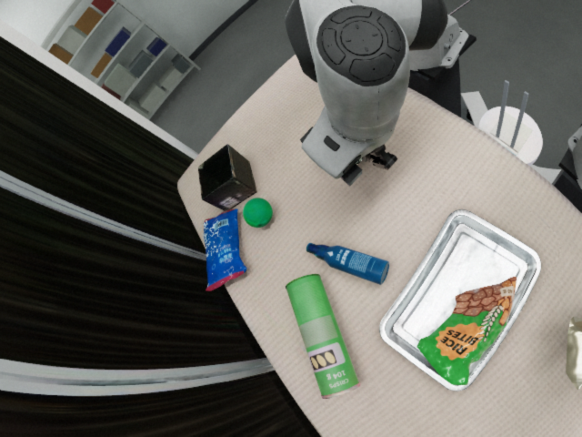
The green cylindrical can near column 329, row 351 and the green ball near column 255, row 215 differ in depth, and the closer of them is the green cylindrical can.
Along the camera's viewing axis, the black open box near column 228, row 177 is 730 millimetres out.
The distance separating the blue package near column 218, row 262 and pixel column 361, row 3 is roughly 546 millimetres.
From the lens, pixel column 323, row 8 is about 191 millimetres away.
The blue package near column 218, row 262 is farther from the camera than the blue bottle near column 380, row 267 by 173 millimetres.
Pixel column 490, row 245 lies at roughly 366 millimetres from the camera.
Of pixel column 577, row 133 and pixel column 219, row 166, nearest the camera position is pixel column 577, row 133.
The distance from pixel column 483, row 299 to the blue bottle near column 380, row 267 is 173 millimetres.
